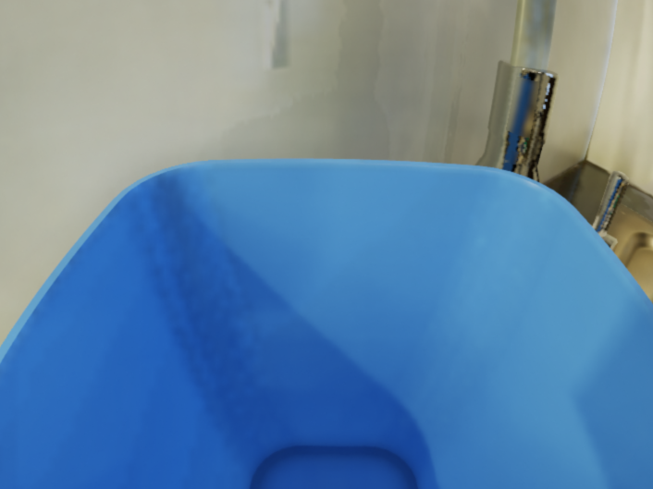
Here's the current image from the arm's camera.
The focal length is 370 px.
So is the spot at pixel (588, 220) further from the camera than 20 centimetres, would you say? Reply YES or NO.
YES
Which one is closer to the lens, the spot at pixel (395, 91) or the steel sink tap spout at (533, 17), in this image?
the steel sink tap spout at (533, 17)
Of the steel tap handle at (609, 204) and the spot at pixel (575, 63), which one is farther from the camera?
the spot at pixel (575, 63)
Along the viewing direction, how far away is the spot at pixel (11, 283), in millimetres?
87 millimetres
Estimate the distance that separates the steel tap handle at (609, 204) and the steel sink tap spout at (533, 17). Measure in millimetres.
75 millimetres
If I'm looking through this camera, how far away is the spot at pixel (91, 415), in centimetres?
4.1 centimetres
